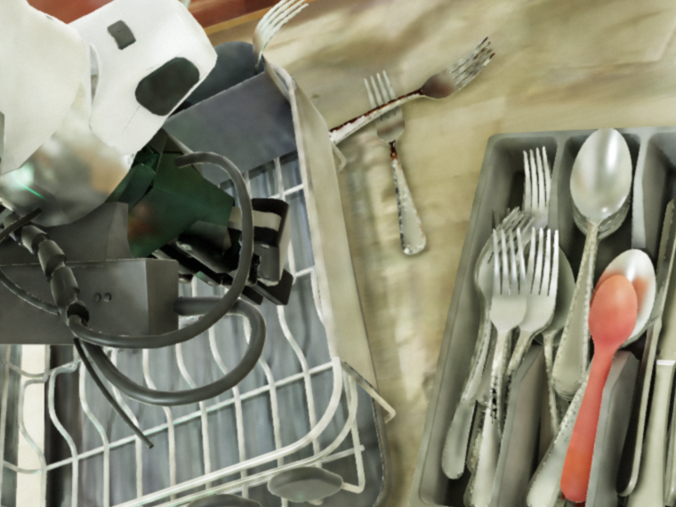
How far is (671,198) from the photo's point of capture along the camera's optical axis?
30.07 inches

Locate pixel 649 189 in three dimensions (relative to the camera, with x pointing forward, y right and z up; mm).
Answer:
(744, 227, 46)

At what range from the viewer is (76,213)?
48.9 centimetres

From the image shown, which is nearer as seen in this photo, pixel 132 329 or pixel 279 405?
pixel 132 329

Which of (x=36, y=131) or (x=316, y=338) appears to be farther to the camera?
(x=316, y=338)

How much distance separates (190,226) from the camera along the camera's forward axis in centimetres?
55.2

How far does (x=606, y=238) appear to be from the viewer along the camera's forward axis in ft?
2.530

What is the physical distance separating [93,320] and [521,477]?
35.2 cm

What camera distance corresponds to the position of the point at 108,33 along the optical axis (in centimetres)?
49.2

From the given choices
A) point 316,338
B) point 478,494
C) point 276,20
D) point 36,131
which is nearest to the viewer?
point 36,131

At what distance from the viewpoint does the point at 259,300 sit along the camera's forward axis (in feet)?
2.149

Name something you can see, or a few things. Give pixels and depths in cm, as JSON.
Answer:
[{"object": "spoon", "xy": [607, 154], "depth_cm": 75.7}, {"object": "fork", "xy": [490, 447], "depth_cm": 70.9}, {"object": "knife", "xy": [640, 401], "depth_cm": 67.5}]

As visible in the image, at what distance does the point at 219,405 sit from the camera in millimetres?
793

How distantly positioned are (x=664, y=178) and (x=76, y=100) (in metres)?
0.481

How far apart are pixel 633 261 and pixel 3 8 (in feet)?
1.543

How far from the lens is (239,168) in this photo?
2.915 ft

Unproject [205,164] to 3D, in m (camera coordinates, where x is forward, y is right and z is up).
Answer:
(0.877, -0.114, 0.076)

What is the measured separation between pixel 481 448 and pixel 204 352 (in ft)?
0.871
